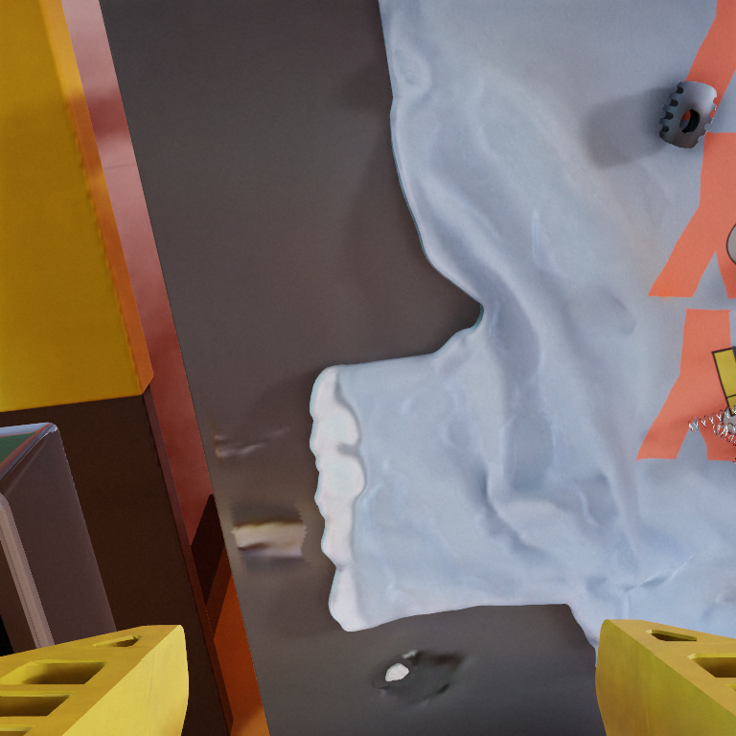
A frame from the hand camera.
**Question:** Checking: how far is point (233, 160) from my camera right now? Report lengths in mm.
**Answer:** 299 mm

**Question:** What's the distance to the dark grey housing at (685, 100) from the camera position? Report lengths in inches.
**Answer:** 11.0 in

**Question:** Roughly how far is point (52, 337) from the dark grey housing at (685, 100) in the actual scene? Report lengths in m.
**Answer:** 0.383 m

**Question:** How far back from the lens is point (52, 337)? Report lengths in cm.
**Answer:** 51.5 cm

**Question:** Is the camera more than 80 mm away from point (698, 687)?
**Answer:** yes

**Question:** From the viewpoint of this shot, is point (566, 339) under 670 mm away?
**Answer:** yes

